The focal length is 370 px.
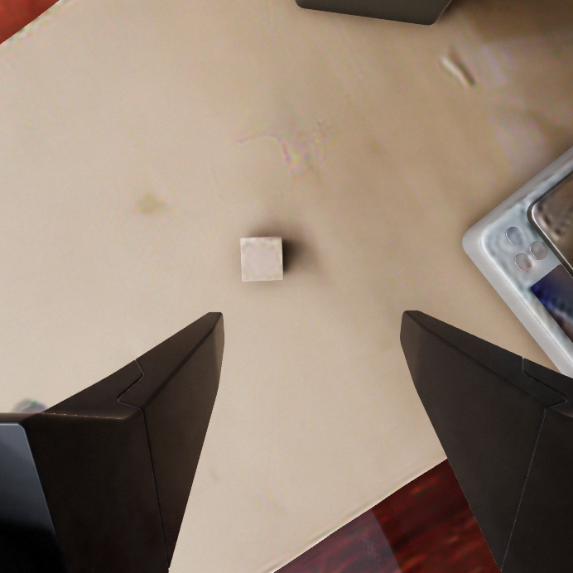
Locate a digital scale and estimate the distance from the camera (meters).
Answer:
(565, 236), 0.163 meters

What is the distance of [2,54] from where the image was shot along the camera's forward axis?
0.533 feet

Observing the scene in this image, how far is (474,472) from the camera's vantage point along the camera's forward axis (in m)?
0.080

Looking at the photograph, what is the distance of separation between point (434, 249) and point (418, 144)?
0.051 meters

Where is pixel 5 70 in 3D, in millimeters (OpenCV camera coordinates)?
(-135, -104, 164)

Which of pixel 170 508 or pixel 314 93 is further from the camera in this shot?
pixel 314 93

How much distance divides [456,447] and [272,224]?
0.399 feet

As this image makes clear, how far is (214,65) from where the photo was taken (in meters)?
0.168

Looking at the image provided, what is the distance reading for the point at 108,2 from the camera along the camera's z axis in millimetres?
162

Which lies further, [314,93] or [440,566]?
[440,566]

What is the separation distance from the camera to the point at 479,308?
0.187 meters

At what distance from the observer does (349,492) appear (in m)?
0.196

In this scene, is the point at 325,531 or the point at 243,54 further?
the point at 325,531

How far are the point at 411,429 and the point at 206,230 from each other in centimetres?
14.0

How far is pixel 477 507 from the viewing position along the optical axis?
0.080m

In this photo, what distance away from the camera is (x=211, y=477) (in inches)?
7.57

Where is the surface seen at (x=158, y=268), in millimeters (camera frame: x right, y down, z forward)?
(-63, -10, 178)

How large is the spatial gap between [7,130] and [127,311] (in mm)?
105

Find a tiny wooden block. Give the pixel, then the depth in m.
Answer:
(262,267), 0.160 m
